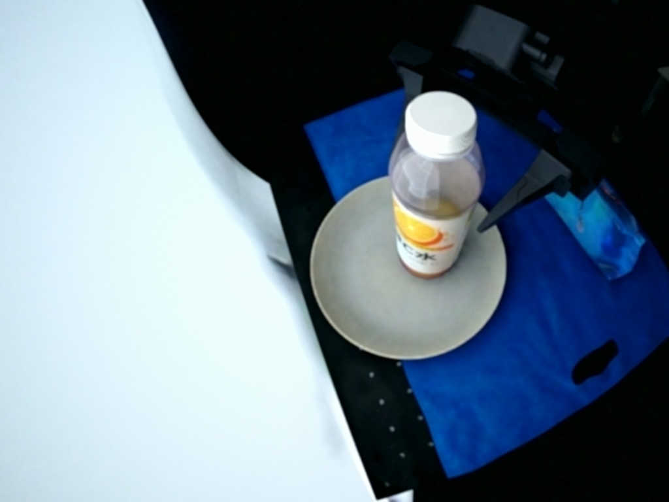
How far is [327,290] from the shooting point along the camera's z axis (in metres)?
0.334

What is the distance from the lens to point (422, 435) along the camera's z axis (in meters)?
0.268

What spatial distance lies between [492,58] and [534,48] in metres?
0.025

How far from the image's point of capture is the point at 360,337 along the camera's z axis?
303 mm

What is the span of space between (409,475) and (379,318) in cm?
16.6

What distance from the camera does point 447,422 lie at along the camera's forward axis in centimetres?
26.5

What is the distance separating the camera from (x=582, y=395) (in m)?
0.237

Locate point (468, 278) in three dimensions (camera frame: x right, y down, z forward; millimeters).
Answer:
(140, 28, 315)

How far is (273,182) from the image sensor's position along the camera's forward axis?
0.425 metres

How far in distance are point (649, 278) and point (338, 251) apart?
397 mm

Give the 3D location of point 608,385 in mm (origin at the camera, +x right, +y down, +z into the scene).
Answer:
(291, 143, 231)

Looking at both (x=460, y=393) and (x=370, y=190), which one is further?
(x=370, y=190)

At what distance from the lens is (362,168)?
0.399m

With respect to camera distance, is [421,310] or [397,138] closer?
[397,138]

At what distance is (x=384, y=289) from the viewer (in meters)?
0.331

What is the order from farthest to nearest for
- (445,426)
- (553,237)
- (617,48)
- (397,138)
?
(617,48)
(553,237)
(445,426)
(397,138)

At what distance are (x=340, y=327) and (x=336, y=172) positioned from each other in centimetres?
20.3

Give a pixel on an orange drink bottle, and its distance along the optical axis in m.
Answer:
(423, 244), 0.243 m
